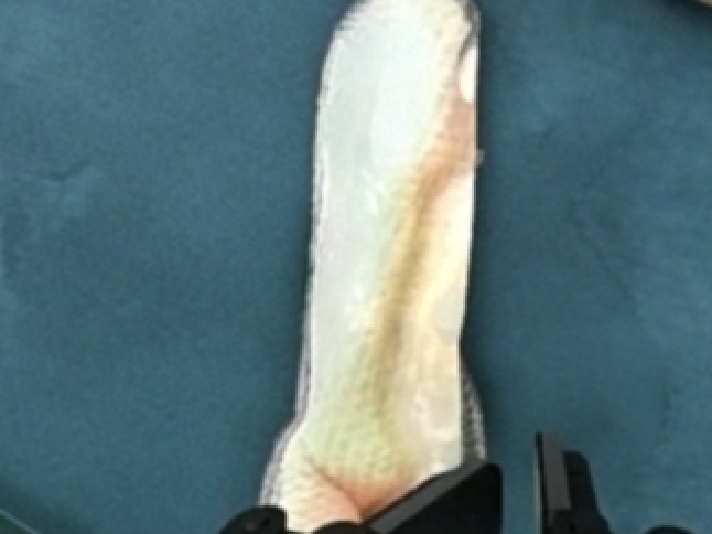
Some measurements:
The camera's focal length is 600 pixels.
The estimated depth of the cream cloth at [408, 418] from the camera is 9 in.
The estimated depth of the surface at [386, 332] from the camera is 10 in.
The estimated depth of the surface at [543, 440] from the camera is 7 in.
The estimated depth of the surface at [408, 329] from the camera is 10 in.
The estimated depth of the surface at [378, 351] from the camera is 10 in.
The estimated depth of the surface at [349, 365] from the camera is 10 in.
